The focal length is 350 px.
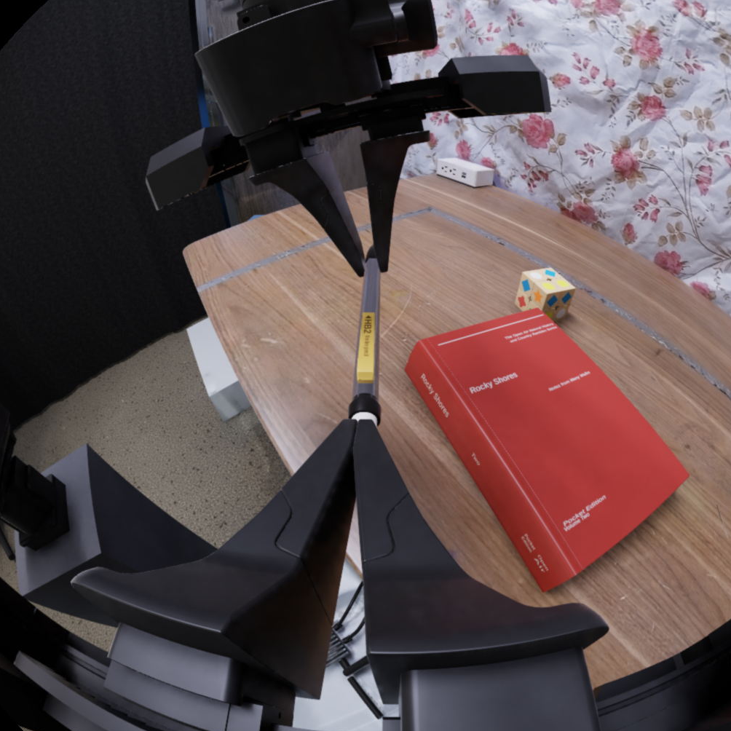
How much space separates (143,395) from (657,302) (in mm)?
1941

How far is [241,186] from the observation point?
5.284 ft

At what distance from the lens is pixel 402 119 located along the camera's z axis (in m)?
0.126

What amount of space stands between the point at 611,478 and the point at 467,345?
174mm

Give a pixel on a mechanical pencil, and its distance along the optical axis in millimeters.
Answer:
(368, 365), 113 millimeters

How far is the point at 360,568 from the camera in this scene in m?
0.221

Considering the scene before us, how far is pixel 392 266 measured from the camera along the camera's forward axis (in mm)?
496

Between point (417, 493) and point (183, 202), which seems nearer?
point (417, 493)

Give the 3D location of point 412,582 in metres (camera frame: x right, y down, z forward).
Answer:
(0.006, 0.031, 0.044)

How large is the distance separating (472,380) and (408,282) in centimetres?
21.9

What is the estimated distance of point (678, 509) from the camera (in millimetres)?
208

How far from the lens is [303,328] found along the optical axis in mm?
408

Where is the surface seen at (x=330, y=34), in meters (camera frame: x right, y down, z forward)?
(-0.011, -0.083, 0.061)

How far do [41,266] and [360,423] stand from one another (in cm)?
196.2

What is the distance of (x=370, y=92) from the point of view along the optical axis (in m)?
0.078

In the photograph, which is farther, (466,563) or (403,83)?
(466,563)

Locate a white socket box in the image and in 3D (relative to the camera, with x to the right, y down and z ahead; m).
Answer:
(485, 177), at (0.286, -0.468, 0.752)

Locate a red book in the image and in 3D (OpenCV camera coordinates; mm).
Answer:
[524,410], at (127, 35, 261)

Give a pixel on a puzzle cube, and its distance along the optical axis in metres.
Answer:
(534, 293), 0.374 metres

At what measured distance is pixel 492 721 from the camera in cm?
2.3
